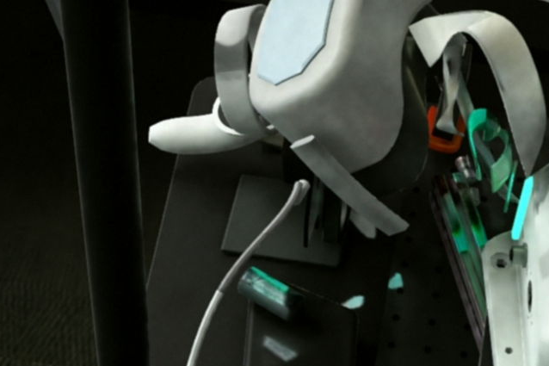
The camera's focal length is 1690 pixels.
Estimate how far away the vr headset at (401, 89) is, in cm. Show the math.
True size ≈ 14.7 cm
Edge pixels: (336, 194), (450, 13)
Size in the image = √((450 − 336)² + (194 − 13)²) = 214 px
Depth = focal length × true size ÷ size in the image = 1690 × 14.7 ÷ 214 = 116.1 cm
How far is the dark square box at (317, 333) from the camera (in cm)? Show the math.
True size ≈ 8.0 cm
Edge pixels: (246, 337), (357, 331)
Size in the image = √((357 − 246)² + (337 − 331)²) = 111 px
Depth = focal length × true size ÷ size in the image = 1690 × 8.0 ÷ 111 = 121.8 cm
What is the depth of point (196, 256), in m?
1.29
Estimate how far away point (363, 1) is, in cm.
112.1
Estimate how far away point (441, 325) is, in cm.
125.0
